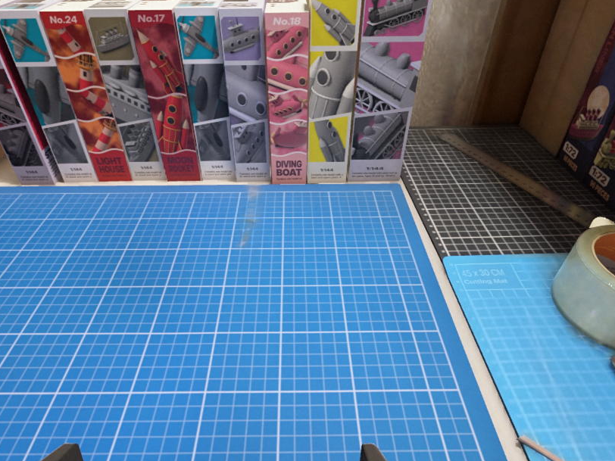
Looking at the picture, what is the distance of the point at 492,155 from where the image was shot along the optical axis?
543mm

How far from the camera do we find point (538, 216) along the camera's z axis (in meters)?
0.436

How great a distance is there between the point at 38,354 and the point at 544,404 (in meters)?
0.350

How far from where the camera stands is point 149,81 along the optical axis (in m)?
0.418

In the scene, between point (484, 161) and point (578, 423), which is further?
point (484, 161)

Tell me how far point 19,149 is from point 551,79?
645mm

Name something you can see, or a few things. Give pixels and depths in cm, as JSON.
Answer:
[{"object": "pink figure box", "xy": [284, 152], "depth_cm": 46.2}, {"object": "dark grey cutting mat", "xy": [497, 219], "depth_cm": 43.0}, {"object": "upright brown cardboard box", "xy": [545, 102], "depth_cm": 55.7}, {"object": "teal figure box", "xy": [56, 129], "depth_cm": 44.3}, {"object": "red orange figure box", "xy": [99, 113], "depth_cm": 43.7}]

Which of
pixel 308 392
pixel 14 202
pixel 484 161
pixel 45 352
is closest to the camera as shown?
pixel 308 392

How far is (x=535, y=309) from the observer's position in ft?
1.088

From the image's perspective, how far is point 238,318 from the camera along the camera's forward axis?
0.319 metres

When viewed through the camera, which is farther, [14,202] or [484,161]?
[484,161]

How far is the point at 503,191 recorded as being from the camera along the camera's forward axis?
0.474m

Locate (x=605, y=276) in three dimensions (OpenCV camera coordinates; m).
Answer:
(0.207, 0.033, 0.293)

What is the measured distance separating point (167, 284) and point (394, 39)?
0.308 metres

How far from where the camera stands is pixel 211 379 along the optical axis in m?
0.275

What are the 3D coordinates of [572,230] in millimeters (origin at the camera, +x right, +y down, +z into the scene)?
(262, 1, 417)

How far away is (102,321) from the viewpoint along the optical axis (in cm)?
31.4

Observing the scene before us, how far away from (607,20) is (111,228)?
1.827ft
